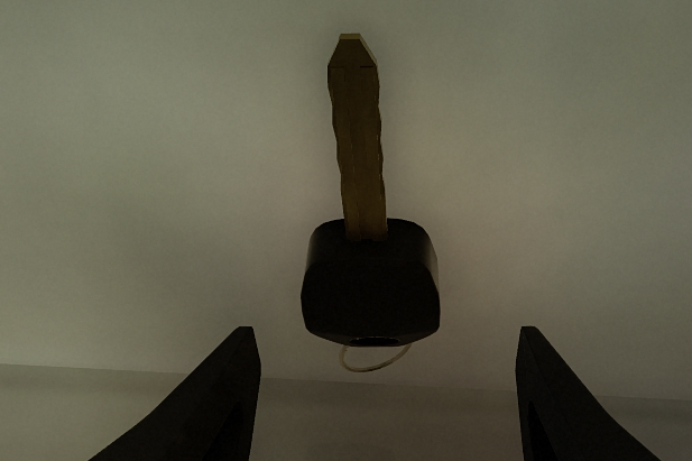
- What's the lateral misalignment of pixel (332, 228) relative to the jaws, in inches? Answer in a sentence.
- The lateral shift required before the jaws line up with pixel (332, 228) is 0.4 in left.
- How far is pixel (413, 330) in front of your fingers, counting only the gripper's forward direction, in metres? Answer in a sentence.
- The remaining forward travel before the fingers are even with pixel (413, 330) is 0.005 m.
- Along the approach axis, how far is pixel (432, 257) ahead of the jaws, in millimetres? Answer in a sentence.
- The fingertips would draw level with pixel (432, 257) after a forward move of 7 mm.
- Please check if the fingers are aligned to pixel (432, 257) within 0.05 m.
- Yes
